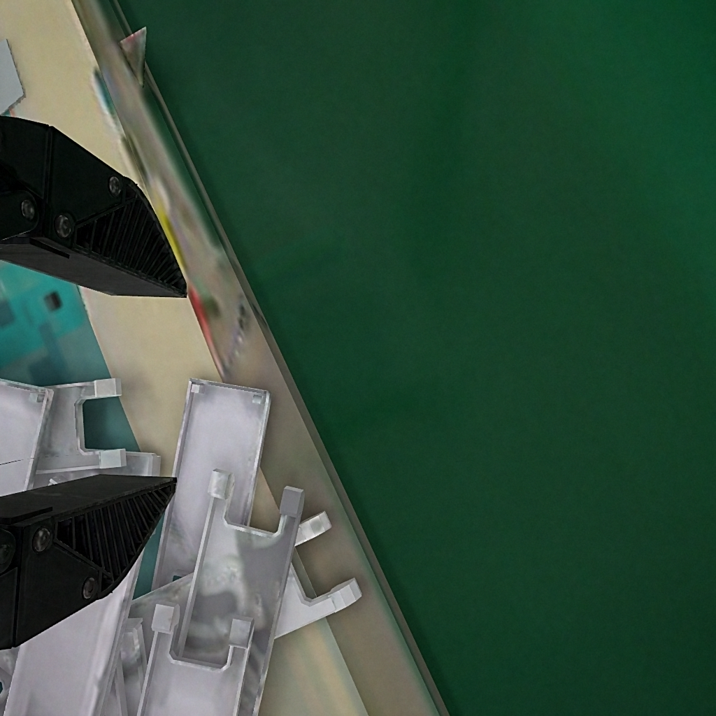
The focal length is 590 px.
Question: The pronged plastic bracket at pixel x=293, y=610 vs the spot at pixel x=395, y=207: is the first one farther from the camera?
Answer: nope

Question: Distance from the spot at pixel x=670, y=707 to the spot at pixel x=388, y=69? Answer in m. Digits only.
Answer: 0.317

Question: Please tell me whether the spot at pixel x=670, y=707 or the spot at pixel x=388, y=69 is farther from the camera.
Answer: spot at pixel x=388, y=69

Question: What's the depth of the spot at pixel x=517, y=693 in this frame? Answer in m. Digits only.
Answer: 0.263

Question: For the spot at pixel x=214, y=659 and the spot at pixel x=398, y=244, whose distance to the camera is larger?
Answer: spot at pixel x=398, y=244

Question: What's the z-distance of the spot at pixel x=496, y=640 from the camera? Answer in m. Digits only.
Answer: 0.265

